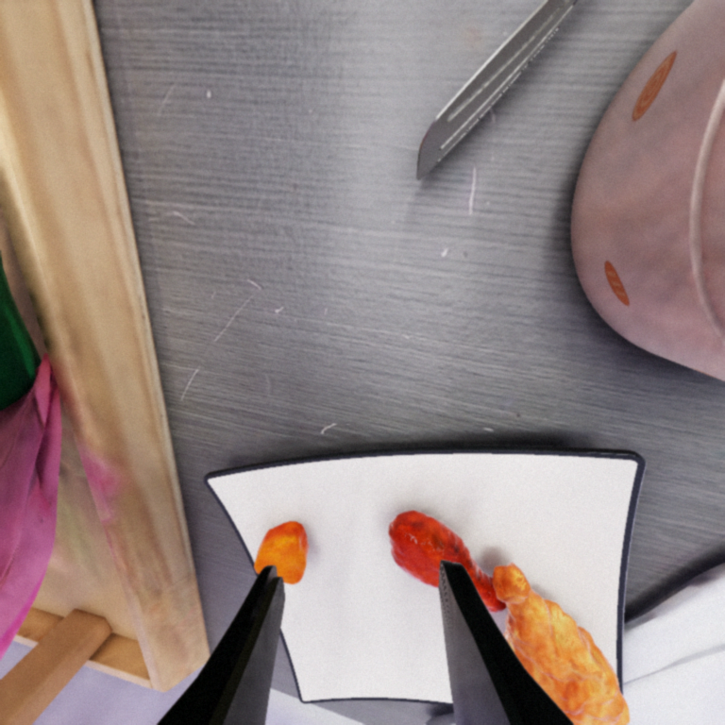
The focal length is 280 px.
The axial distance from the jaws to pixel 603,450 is 35 millimeters.
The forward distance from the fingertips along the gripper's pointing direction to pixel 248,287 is 78 millimeters.
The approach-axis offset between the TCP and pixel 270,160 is 61 millimeters.
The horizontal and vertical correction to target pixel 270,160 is 42 millimeters left and 157 millimeters up.
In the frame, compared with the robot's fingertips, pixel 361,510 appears higher.
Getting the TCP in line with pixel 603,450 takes 98 millimeters right and 31 millimeters up.
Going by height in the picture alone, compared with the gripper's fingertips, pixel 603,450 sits higher.
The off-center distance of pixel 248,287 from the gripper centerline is 61 millimeters left.
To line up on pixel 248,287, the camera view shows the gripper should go up.
